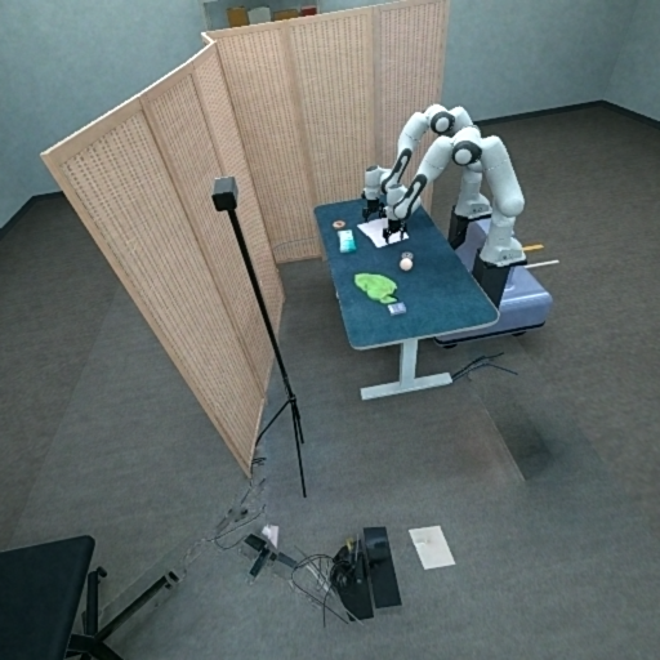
Tell me how wide the green cloth at (383, 290) is.
The true width of the green cloth at (383, 290) is 0.23 meters.
What's the distance to the green cloth at (383, 290) from the camera position?
Measured from the camera, the green cloth at (383, 290) is 1.87 meters away.
